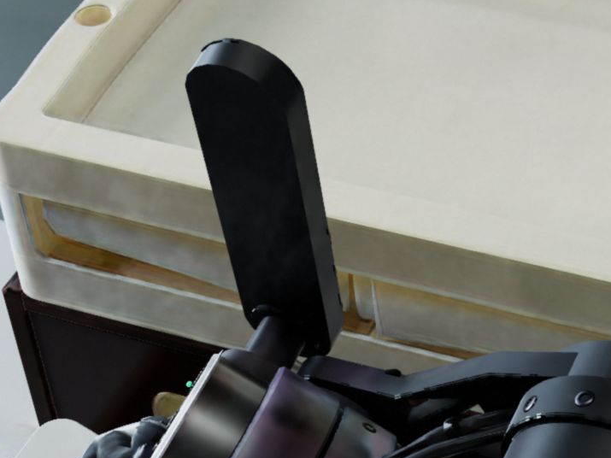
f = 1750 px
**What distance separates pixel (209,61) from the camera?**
Approximately 0.373 m

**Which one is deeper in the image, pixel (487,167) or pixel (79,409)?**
Pixel (79,409)

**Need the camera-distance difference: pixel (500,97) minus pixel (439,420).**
Approximately 0.399 m

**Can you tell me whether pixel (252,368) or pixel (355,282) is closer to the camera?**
Pixel (252,368)

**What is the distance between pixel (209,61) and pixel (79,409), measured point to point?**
Approximately 0.557 m

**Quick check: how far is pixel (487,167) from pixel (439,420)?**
Approximately 0.372 m

